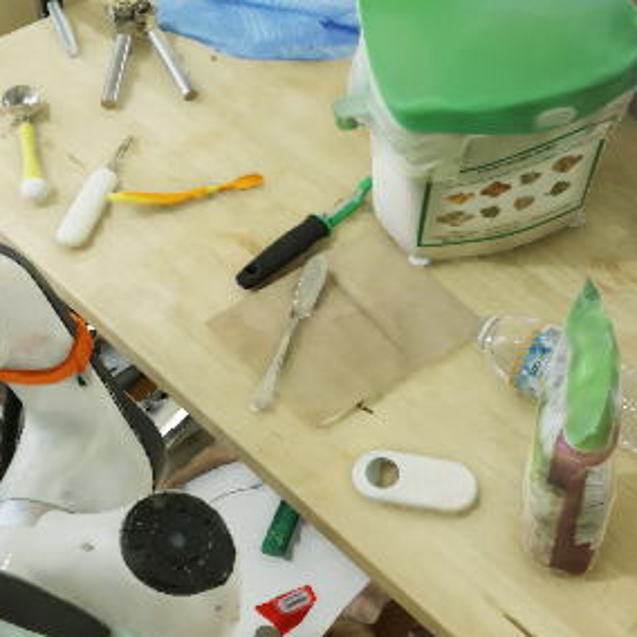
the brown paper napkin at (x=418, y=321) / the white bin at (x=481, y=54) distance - 10 inches
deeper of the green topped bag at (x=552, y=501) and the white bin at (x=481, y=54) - the white bin
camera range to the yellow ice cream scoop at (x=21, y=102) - 53 inches
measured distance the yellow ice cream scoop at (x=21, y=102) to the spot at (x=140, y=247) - 11 inches
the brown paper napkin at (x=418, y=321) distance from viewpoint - 45 inches
